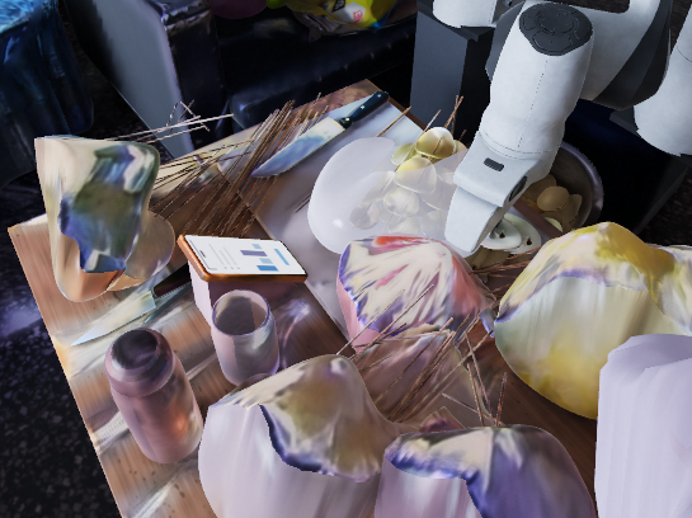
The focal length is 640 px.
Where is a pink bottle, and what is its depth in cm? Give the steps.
Pixel: (146, 382)
Endpoints: (120, 411), (187, 378)
Span in pixels = sqrt((187 - 120)^2 + (411 - 378)^2) = 75 px
Actual span ≈ 7.1 cm
Depth = focal length * actual span / span in pixels = 640 * 7.1 / 75 = 60.6 cm
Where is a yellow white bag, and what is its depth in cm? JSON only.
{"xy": [559, 359], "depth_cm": 67.9}
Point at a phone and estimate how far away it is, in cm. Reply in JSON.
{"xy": [210, 262], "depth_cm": 74.4}
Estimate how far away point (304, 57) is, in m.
1.370
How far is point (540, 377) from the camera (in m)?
0.700
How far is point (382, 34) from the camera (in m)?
1.420
